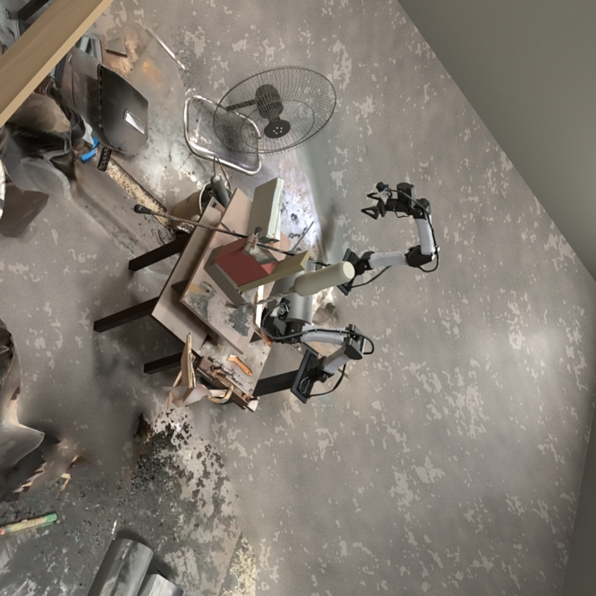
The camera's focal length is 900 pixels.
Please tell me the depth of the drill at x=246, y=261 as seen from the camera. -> 323cm.
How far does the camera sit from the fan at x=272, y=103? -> 438cm.
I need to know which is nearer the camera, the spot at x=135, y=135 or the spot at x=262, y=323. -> The spot at x=262, y=323.
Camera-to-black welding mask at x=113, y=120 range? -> 397cm.
